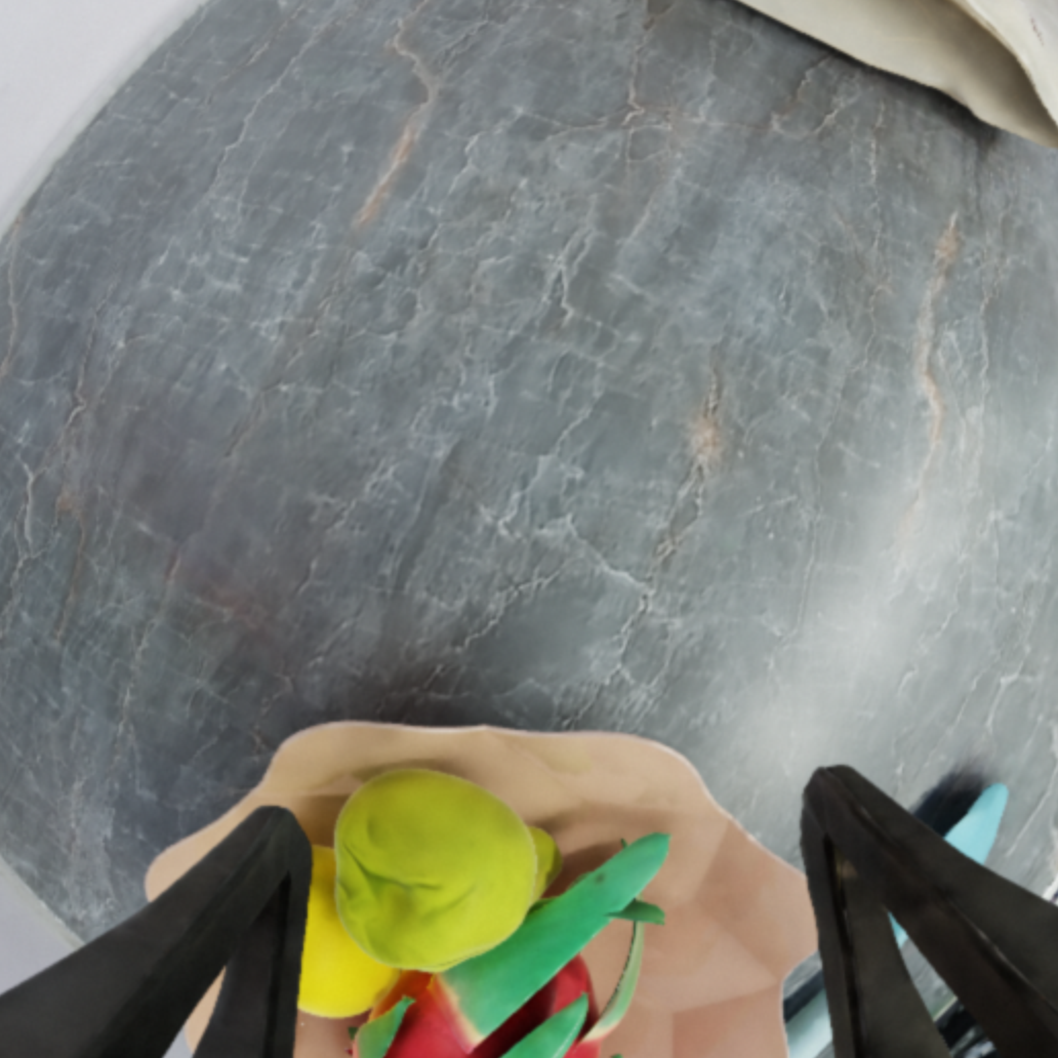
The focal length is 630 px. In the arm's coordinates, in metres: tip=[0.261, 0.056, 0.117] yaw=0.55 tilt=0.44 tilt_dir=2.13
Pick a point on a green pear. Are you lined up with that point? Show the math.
Green pear: at (443, 841)
Where the gripper would land: (539, 651)
Error right in the image: about -0.029 m
Error up in the image: about -0.037 m
Image right, in the arm's axes = (cos(yaw), sin(yaw)) = (cos(0.55), sin(0.55)) = (0.853, 0.523)
Image up, in the arm's axes = (-sin(yaw), cos(yaw)) = (-0.523, 0.853)
Move = error right * image right + error up * image up = -0.029 * (0.853, 0.523) + (-0.037) * (-0.523, 0.853) = (-0.005, -0.047) m
Target = tip + move = (0.261, 0.056) + (-0.005, -0.047) = (0.256, 0.009) m
Length of the move = sqrt((-0.005)^2 + (-0.047)^2) = 0.047 m
Lined up (within 0.02 m)? 0.047 >= 0.02, so no
